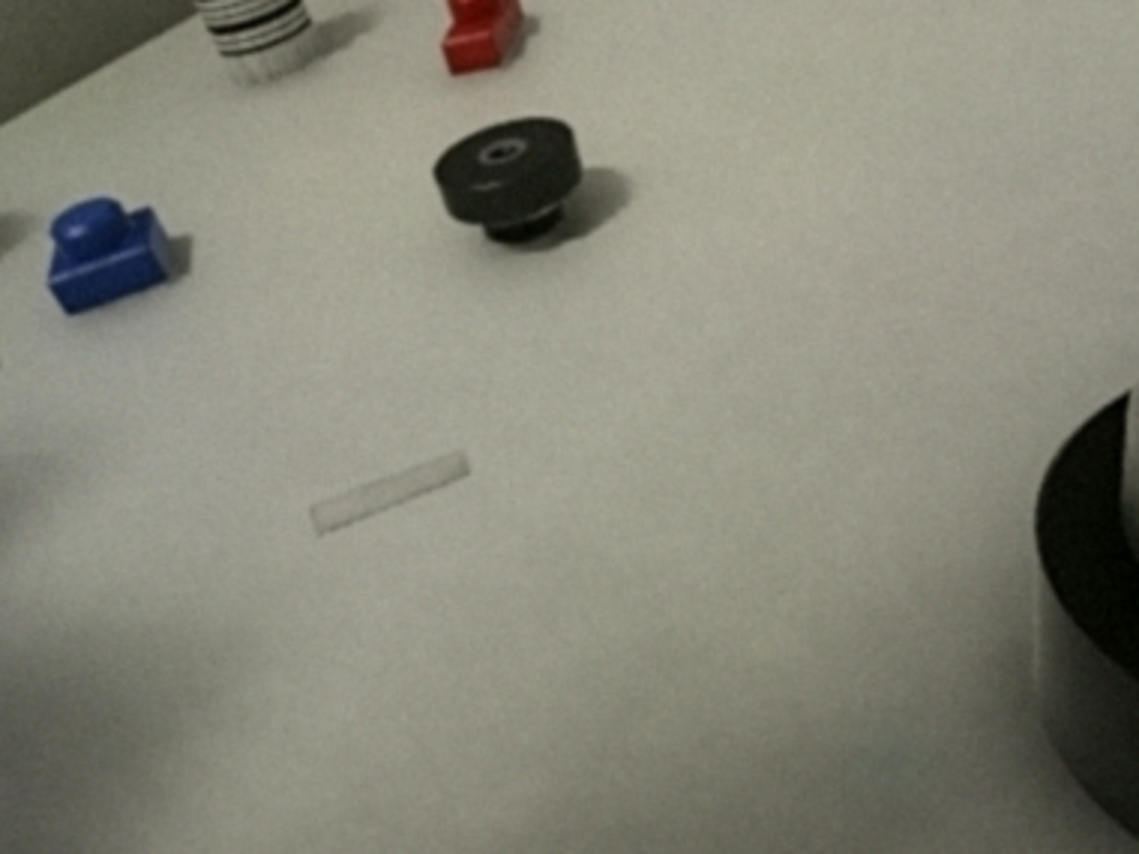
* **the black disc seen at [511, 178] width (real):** 0.032 m
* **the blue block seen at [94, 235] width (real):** 0.031 m
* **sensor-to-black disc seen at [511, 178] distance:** 0.248 m
